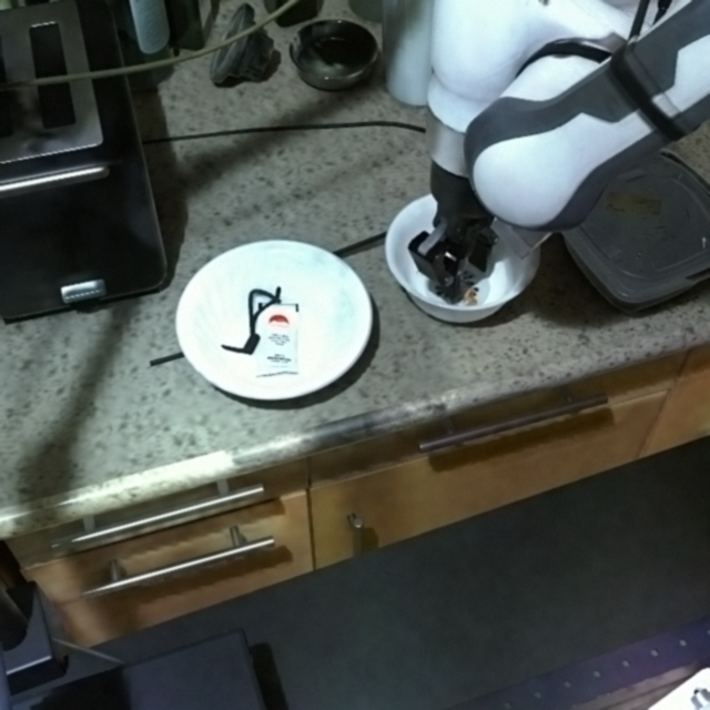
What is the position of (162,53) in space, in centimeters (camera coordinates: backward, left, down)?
(-118.7, 21.5, -33.7)

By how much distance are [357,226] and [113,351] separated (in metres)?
0.279

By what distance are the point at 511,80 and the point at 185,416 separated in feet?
1.378

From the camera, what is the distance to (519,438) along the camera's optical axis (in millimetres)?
1158

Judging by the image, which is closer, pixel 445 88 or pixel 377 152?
pixel 445 88

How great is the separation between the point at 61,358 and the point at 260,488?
224 mm

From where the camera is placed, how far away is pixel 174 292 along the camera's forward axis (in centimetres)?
104.9

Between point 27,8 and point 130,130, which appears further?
point 27,8

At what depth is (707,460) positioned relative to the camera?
3.126ft

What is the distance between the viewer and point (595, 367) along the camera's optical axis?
3.307 ft

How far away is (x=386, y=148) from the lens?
3.804 ft

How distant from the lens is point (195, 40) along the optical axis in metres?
1.232

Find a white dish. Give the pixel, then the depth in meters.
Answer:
(335, 313), 1.017 meters

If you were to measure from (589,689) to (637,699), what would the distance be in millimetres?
38

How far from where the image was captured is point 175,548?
3.670 feet

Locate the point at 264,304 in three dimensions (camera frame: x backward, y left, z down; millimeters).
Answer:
(-1028, 88, -49)

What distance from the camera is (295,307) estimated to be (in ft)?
3.366

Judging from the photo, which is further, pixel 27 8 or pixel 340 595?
pixel 27 8
